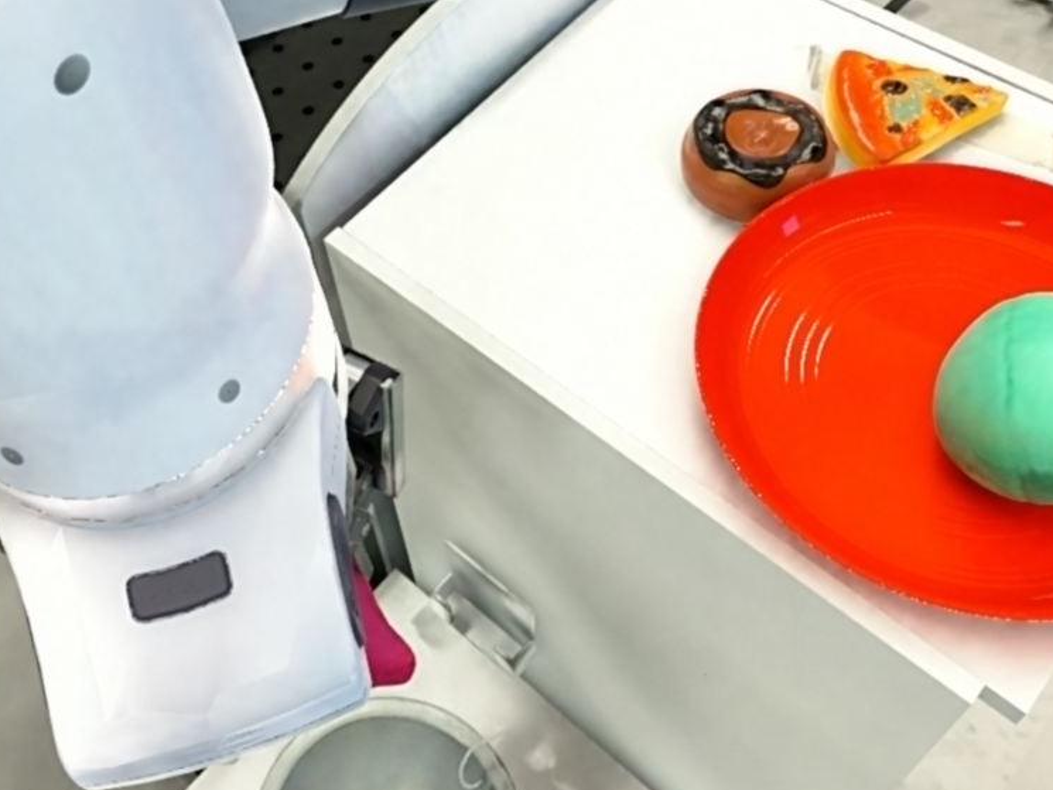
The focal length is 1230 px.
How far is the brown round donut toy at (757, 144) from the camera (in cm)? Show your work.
Actual span ≈ 5.9 cm
Opposite edges: (687, 186), (816, 111)
Span in pixels = √((816 - 687)² + (186 - 111)²) = 149 px
Depth = focal length × actual span / span in pixels = 1230 × 5.9 / 149 = 48.7 cm
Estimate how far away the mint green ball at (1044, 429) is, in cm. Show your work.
Actual span ≈ 6.7 cm
Opposite edges: (1044, 292), (1044, 504)
Span in pixels = 504 - 292 = 212 px
Depth = focal length × actual span / span in pixels = 1230 × 6.7 / 212 = 38.9 cm
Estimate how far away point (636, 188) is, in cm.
51.7
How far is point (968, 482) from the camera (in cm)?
41.9
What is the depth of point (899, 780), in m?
0.457
